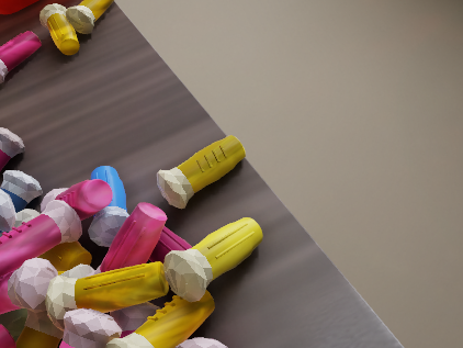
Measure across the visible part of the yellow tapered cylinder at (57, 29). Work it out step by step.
Real size ≈ 2.0 cm
Edge pixels: (50, 33), (71, 25)
Size in pixels = √((71 − 50)² + (33 − 25)²) = 22 px
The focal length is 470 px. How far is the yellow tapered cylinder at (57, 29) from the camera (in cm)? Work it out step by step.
Distance from the camera = focal length × real size / size in pixels = 470 × 2.0 / 22 = 42.7 cm
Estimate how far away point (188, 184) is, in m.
0.274
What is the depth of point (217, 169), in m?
0.282
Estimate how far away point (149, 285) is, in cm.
22.2
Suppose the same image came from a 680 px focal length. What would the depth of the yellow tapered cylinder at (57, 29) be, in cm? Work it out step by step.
Distance from the camera = focal length × real size / size in pixels = 680 × 2.0 / 22 = 61.8 cm
